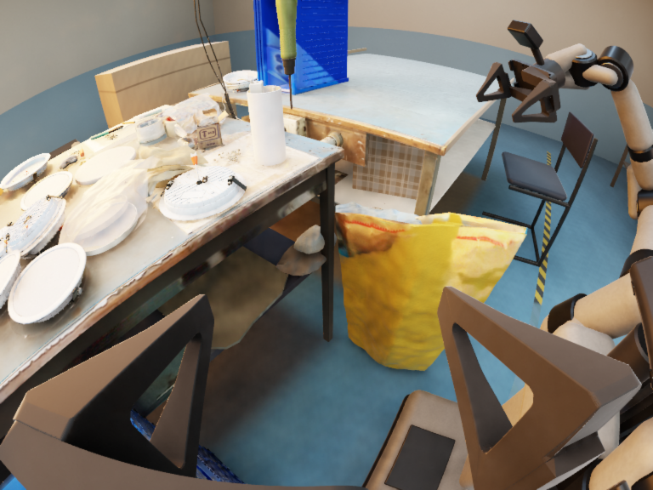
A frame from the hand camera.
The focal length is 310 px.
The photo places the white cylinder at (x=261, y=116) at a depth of 56.3cm.
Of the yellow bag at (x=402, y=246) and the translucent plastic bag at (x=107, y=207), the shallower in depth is the translucent plastic bag.
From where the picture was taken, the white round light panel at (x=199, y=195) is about 51.5cm away.
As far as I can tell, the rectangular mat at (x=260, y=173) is 61.9cm from the camera.
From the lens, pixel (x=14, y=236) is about 39.6cm away.
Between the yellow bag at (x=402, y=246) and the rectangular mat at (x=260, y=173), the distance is 37.1cm.
